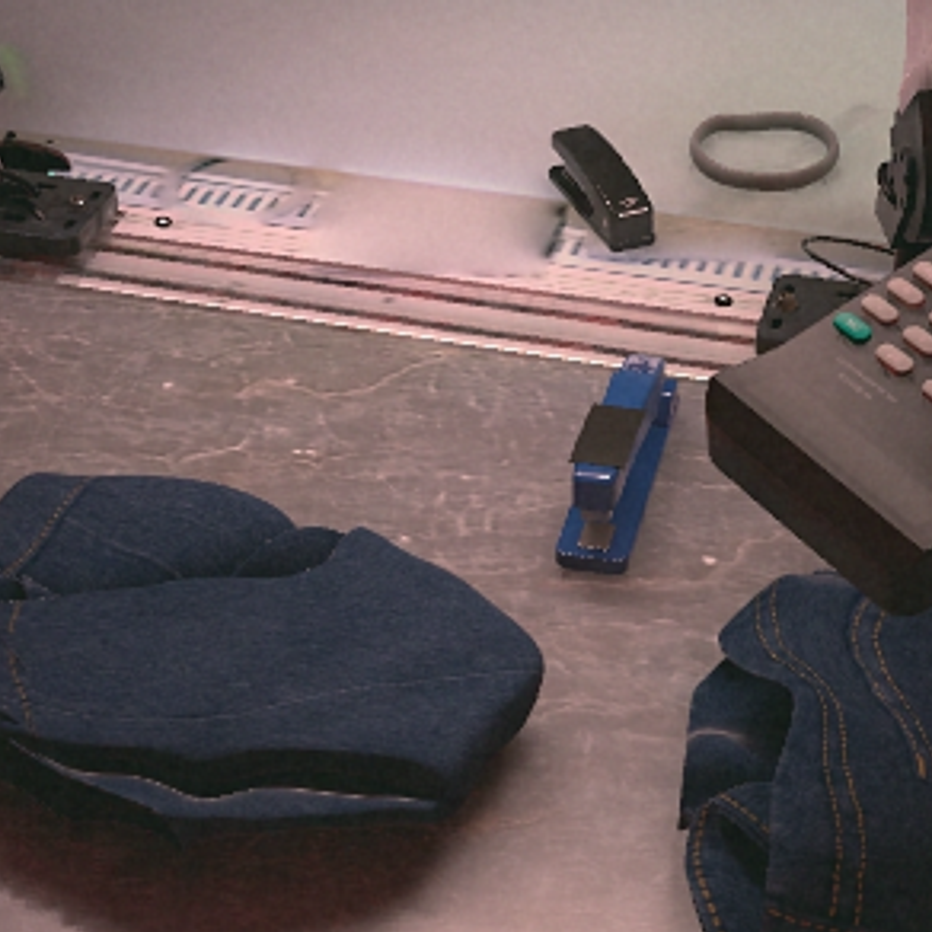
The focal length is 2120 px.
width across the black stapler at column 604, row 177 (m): 0.043
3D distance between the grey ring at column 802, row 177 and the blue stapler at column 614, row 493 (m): 0.395
